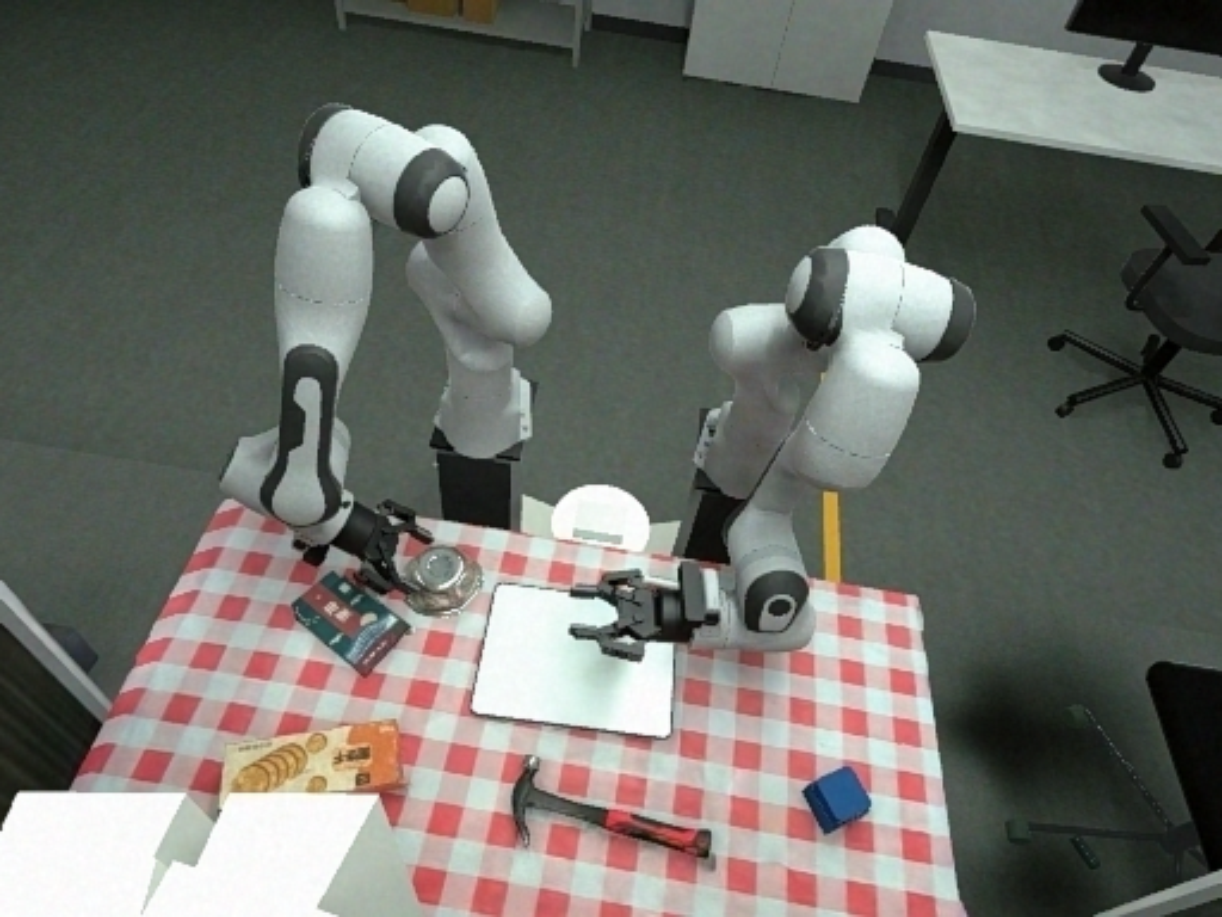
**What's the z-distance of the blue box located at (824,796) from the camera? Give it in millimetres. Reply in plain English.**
1099 mm from the camera.

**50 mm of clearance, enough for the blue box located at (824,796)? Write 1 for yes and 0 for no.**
0

